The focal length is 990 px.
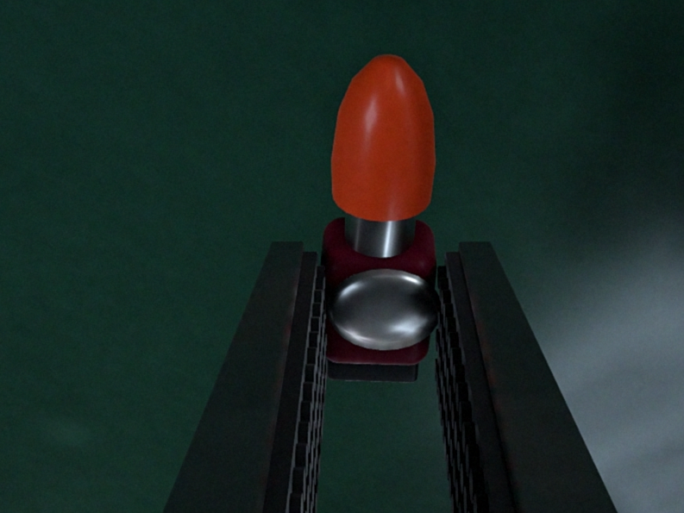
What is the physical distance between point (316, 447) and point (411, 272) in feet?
0.102

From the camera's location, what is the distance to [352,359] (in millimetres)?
142

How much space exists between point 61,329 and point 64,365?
0.035 ft

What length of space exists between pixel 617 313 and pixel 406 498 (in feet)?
0.250

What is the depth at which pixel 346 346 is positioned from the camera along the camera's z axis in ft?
0.460

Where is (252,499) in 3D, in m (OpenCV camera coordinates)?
(-0.008, 0.020, 0.083)

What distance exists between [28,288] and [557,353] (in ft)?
0.380

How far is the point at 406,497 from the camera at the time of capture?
0.822 feet

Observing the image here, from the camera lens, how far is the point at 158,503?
0.831 feet

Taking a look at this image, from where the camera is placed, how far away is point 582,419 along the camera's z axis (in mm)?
232

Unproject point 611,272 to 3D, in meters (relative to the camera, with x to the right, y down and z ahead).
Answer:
(0.057, 0.003, 0.205)

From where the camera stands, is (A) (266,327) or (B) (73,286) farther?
(B) (73,286)

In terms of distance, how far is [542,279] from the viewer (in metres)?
0.207

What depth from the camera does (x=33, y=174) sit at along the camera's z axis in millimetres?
193

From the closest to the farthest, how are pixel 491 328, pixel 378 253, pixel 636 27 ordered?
pixel 491 328
pixel 378 253
pixel 636 27

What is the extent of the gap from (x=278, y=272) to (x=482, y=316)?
0.028 m

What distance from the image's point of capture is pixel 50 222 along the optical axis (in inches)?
7.88

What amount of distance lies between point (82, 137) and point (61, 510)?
0.113 metres

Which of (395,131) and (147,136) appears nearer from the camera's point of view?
(395,131)

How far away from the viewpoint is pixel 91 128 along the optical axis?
187mm

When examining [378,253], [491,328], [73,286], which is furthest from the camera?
[73,286]

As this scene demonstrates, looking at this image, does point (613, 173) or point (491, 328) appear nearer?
point (491, 328)

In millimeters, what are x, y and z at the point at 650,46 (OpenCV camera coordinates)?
(55, -37, 174)
